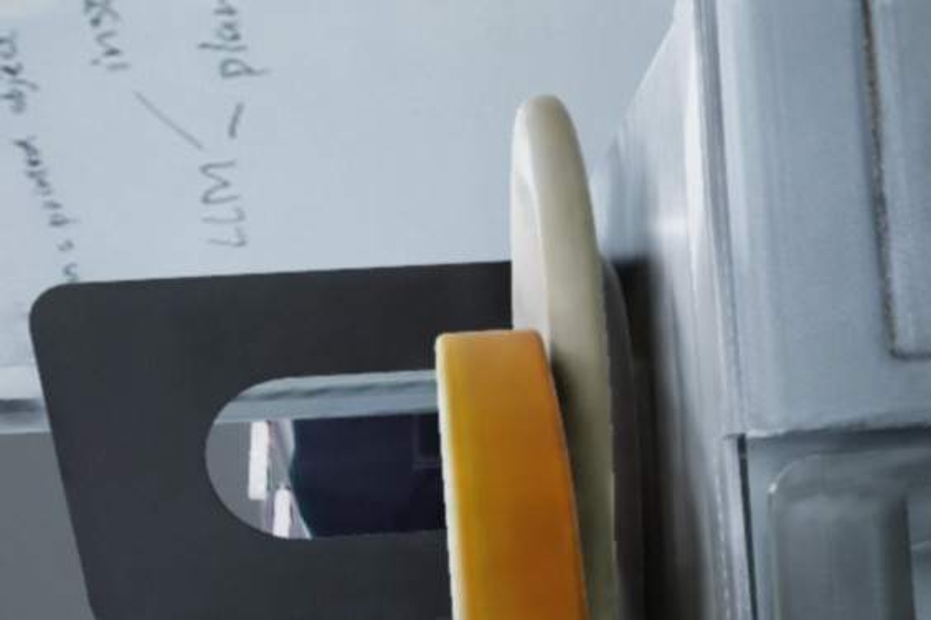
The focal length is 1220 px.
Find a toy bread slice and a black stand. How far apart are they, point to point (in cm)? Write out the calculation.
Toy bread slice: pixel (517, 505), depth ≈ 19.5 cm
Black stand: pixel (136, 401), depth ≈ 35.1 cm
Difference across the image ≈ 11.2 cm
Depth difference = 35.1 - 19.5 = 15.6 cm
Total distance = √(difference across the image² + depth difference²) = √(11.2² + 15.6²) = 19.2 cm
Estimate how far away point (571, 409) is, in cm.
23.1
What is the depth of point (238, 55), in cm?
98.6
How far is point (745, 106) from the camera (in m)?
0.19
